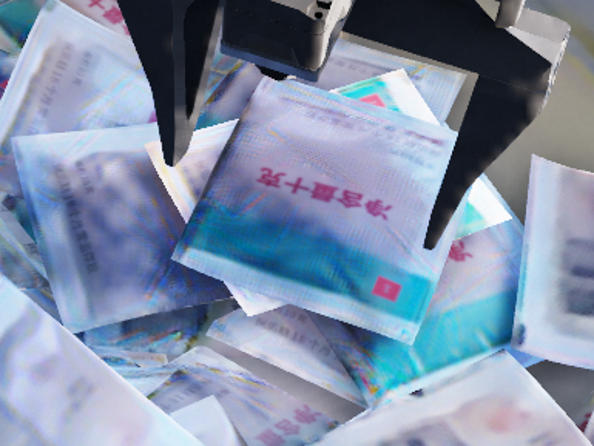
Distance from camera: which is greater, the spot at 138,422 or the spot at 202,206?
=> Looks like the spot at 202,206.
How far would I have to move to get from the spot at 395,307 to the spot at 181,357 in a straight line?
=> The distance is about 0.073 metres.
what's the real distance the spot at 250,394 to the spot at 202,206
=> Best guess: 0.065 metres.
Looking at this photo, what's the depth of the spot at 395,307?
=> About 0.489 metres from the camera.
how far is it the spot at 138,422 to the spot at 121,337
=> 0.070 metres or so.
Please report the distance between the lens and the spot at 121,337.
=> Close to 0.507 metres.
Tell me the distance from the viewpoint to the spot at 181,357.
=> That's 0.503 metres.
